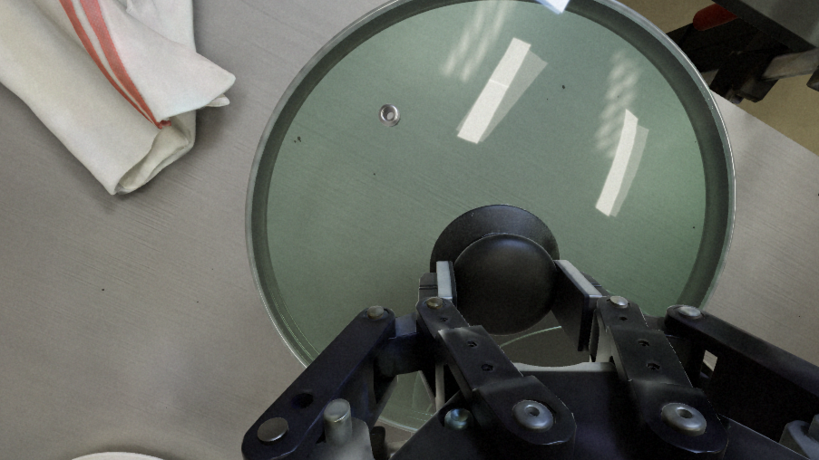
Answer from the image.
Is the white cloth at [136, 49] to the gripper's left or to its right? Left.
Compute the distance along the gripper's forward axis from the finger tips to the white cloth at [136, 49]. 112 millimetres.
